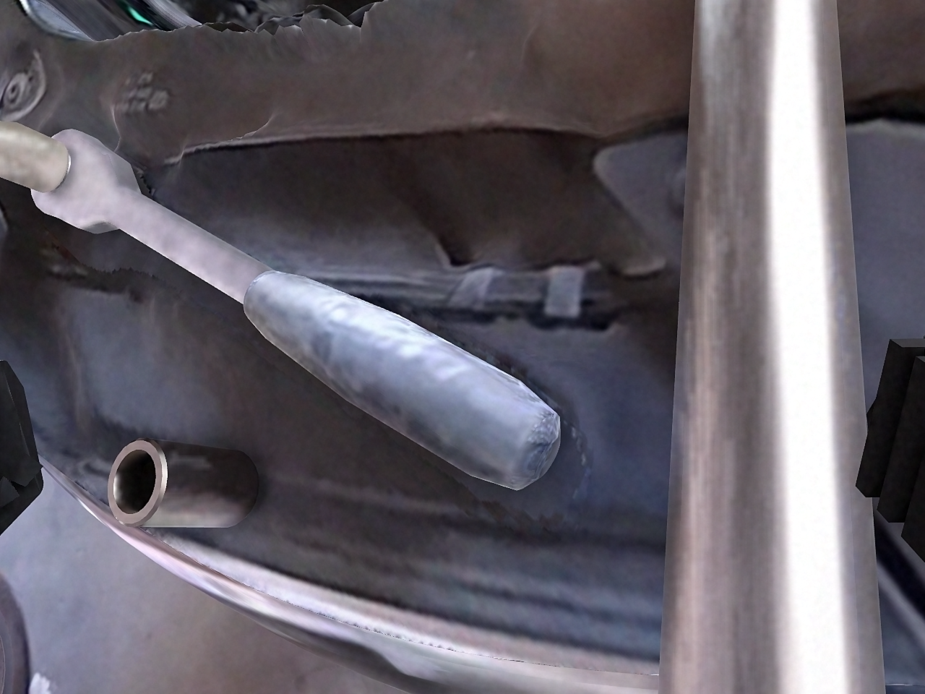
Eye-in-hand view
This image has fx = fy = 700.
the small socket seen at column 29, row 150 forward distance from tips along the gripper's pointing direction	8.4 inches.
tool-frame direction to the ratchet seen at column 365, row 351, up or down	Down.
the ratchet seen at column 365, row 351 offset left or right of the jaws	Left: 1.0 inches.
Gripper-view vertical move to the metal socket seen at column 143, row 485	Down.
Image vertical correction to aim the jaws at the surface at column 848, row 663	Down.
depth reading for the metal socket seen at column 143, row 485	8.5 inches.
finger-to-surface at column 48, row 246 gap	11.9 inches.
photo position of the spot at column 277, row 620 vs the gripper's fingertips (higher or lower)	Lower.
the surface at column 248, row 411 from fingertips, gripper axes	Left: 2.8 inches, down: 3.1 inches, forward: 5.9 inches.
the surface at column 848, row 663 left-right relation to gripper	Right.
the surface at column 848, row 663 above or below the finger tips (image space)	Below.
